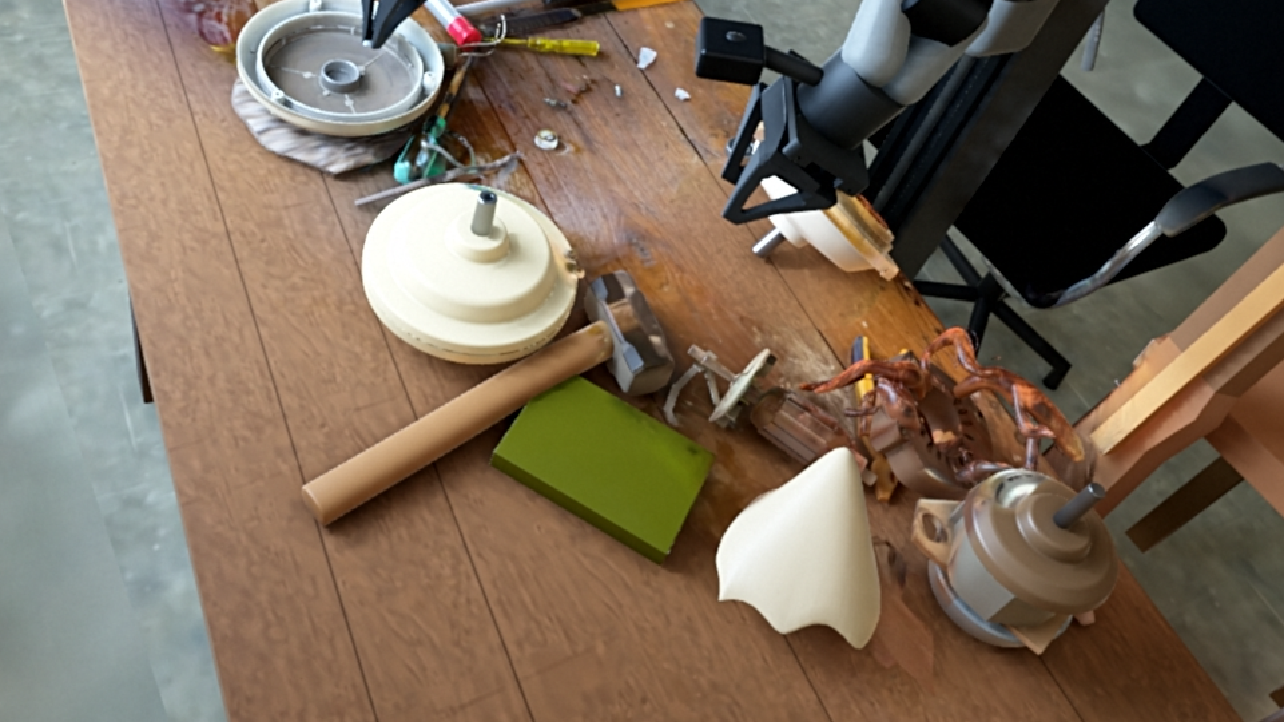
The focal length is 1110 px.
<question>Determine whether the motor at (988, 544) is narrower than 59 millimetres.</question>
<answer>no</answer>
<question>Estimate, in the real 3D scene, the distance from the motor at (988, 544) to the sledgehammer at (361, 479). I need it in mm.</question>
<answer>Straight line: 453 millimetres.</answer>
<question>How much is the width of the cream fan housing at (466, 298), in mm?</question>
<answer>My estimate is 179 millimetres.</answer>
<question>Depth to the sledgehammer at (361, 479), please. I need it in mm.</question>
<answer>About 809 millimetres.</answer>
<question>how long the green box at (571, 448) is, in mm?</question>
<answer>150 millimetres.</answer>
